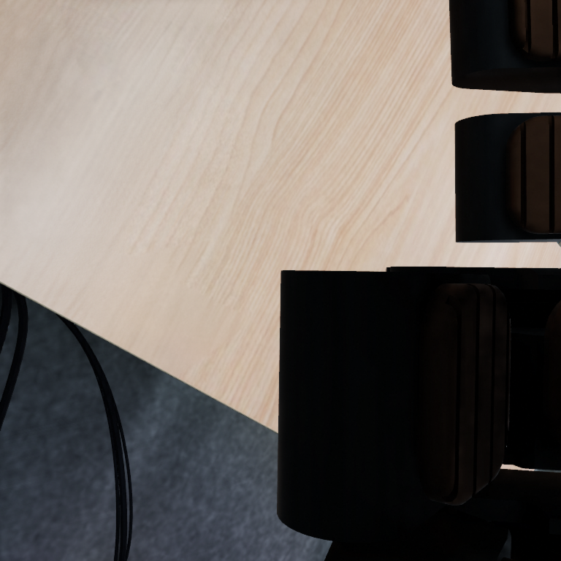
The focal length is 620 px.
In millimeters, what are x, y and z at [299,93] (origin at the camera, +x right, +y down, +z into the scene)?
(10, -96, 320)

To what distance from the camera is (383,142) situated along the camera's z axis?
357mm

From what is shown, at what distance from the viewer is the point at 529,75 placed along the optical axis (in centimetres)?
9.5

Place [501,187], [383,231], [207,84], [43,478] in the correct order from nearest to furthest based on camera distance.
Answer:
[501,187] → [207,84] → [383,231] → [43,478]

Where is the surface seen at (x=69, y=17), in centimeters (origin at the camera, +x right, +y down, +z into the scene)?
(-8.5, -10.6, 25.1)

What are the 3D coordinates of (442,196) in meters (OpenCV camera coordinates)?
(0.101, -0.052, 0.391)

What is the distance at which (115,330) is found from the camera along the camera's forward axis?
0.276 meters

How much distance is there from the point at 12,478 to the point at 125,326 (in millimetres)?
686

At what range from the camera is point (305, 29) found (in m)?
0.318

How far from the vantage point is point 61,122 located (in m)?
0.253

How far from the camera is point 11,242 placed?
247 millimetres

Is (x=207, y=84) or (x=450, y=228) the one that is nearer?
(x=207, y=84)

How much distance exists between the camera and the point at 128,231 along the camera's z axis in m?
0.274

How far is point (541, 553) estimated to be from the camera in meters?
0.069

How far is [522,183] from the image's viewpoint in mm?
94

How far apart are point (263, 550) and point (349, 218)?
917 mm

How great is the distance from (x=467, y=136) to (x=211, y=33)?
0.219m

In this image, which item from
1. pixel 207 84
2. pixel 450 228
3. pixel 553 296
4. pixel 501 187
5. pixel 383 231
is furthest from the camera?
pixel 450 228

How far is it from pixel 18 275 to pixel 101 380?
679mm

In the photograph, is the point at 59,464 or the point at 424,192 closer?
the point at 424,192

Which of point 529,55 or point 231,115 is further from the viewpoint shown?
point 231,115

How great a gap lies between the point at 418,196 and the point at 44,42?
0.737ft

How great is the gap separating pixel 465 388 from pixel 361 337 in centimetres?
1.1
